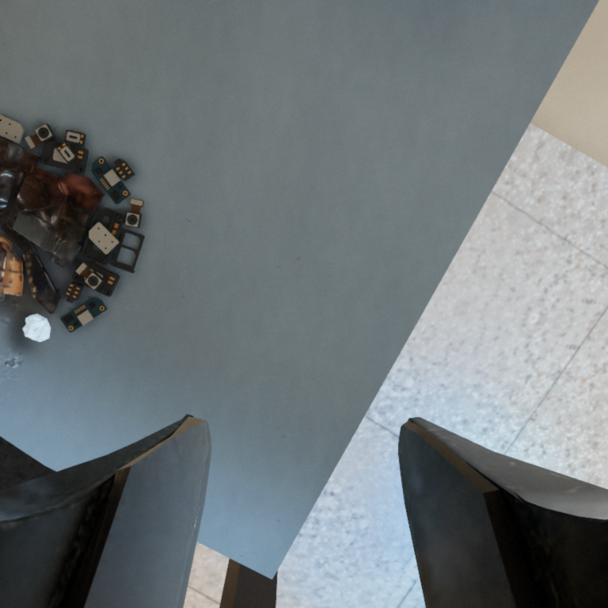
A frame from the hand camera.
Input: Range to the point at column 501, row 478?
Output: The point at column 501, row 478 sits about 0.071 m away.
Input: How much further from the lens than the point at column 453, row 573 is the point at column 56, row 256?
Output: It's 0.263 m deeper.
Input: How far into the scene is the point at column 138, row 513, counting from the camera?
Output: Around 0.077 m.
